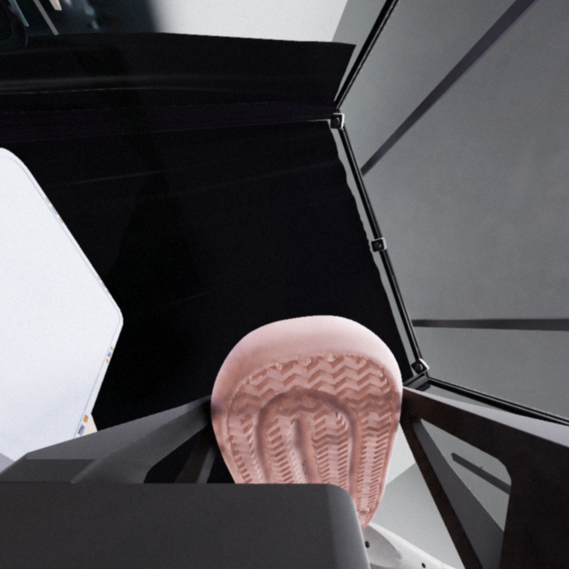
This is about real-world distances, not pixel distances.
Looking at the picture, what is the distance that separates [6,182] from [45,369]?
19.6 cm

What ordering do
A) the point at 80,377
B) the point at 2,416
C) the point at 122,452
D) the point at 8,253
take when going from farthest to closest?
the point at 80,377, the point at 8,253, the point at 2,416, the point at 122,452

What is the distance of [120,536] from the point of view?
0.114 ft

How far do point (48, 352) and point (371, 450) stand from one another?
281 millimetres

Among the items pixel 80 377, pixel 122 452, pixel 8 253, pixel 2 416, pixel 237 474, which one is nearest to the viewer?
pixel 122 452

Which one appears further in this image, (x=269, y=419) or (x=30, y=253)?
(x=30, y=253)

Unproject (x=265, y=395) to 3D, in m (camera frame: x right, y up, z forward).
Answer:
(-0.005, -0.045, 0.086)

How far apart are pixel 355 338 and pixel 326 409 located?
0.034 meters

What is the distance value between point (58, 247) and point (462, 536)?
417 mm

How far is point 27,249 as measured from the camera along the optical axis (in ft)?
0.801

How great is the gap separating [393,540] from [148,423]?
70.2 centimetres

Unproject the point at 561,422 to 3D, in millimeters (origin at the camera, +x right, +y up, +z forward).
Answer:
(1186, -589, 808)

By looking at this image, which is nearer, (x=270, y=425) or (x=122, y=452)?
(x=122, y=452)

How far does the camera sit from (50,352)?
0.721ft

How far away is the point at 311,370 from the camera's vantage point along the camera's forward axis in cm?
8.3

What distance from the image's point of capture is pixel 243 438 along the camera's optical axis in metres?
0.094

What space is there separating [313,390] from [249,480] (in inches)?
2.60

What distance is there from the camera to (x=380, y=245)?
137.0 centimetres

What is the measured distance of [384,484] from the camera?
12.9 cm

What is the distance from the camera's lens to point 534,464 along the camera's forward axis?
0.145ft

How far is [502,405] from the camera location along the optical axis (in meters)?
1.012

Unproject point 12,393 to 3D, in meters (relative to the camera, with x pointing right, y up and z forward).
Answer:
(-0.192, -0.081, 0.173)

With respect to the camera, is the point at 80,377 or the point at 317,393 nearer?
the point at 317,393
